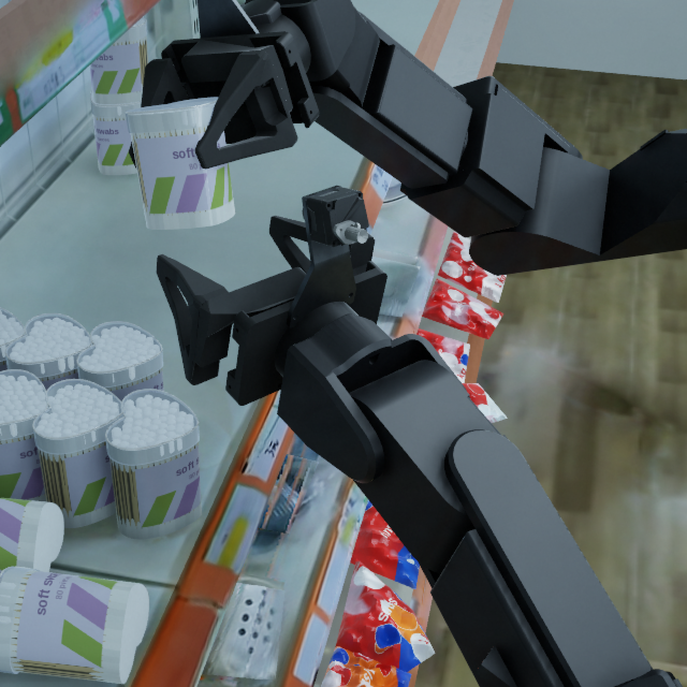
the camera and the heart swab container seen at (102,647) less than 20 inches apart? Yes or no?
no
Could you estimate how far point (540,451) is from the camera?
approximately 97.6 inches
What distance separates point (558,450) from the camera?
approximately 97.7 inches
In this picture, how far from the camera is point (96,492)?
approximately 31.0 inches
